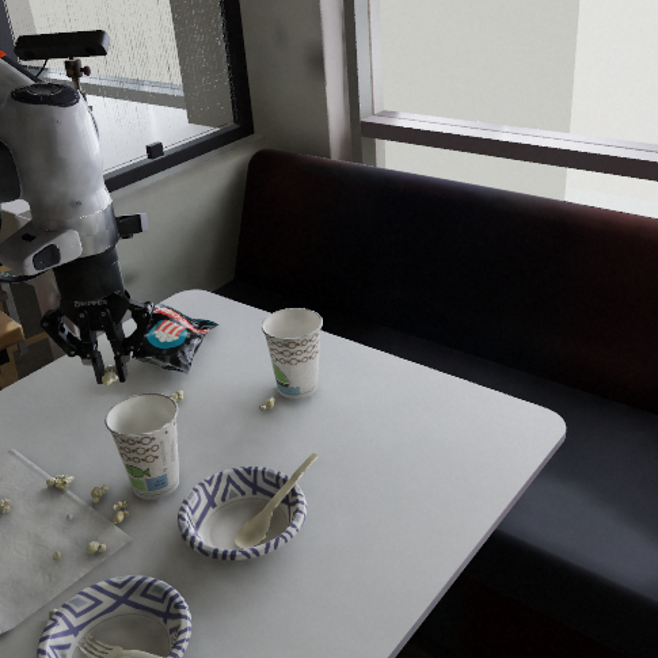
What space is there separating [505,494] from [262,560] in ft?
1.002

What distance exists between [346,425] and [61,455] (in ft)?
1.302

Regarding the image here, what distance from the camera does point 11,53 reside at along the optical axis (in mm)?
1488

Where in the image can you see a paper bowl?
(145, 622)

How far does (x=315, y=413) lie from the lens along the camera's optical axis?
3.774ft

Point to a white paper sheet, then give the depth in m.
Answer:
(22,548), 0.948 m

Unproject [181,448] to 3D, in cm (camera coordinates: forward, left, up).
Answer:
(109.8, 20.3, -16.4)

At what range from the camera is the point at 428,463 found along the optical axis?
104.4 centimetres

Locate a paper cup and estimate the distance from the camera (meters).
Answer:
[148, 445], 0.957 meters

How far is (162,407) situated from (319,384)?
27.7cm

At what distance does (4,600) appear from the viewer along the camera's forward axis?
882mm

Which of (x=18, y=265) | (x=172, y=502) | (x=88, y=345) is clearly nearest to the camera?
(x=18, y=265)

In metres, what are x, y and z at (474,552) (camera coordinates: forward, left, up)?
(0.919, -0.164, -0.253)

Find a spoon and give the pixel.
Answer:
[262,524]

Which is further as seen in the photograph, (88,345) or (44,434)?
(44,434)

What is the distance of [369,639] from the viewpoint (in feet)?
2.686

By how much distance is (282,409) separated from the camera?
1163mm

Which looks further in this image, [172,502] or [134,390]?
[134,390]

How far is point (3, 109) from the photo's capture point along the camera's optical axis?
0.807 metres

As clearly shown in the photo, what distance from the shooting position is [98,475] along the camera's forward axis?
3.472 ft

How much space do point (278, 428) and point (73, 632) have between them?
39.6cm
